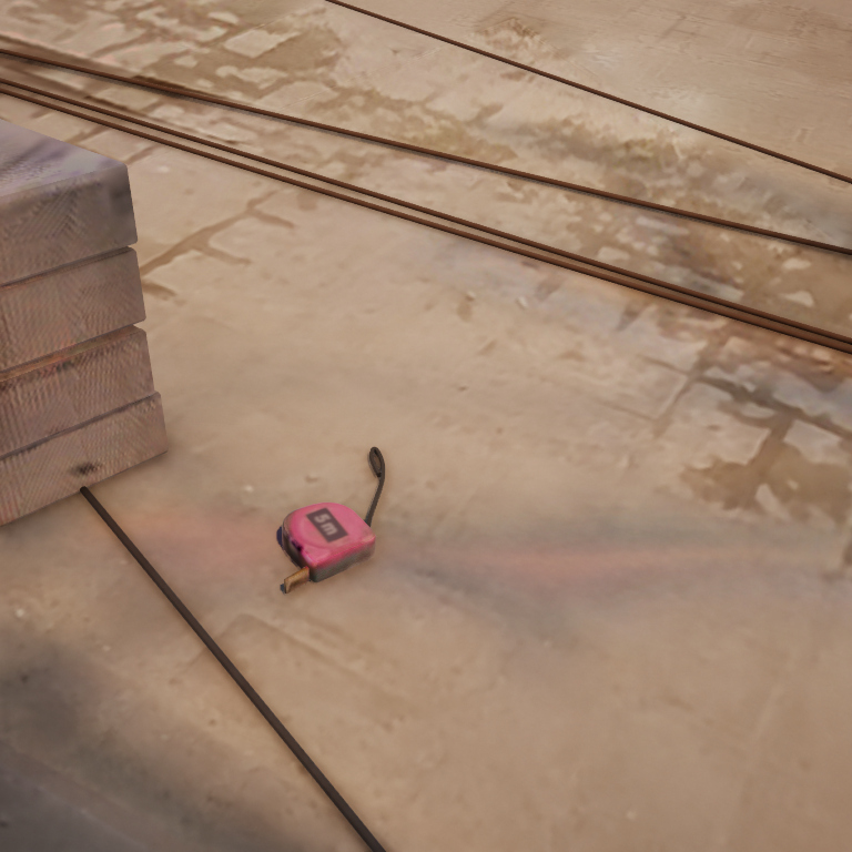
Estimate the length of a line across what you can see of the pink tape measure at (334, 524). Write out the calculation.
Actual span ≈ 6.7 cm
Edges: (318, 503), (364, 562)
Apparent span = √((364 − 318)² + (562 − 503)²) = 75 px
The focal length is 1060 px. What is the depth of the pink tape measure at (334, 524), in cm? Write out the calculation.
Depth = focal length × actual span / apparent span = 1060 × 6.7 / 75 = 94.7 cm
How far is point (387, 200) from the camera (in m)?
1.435
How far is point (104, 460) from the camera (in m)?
0.976
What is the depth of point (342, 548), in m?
0.901
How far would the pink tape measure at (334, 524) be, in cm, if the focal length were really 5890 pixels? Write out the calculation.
Depth = focal length × actual span / apparent span = 5890 × 6.7 / 75 = 526.2 cm
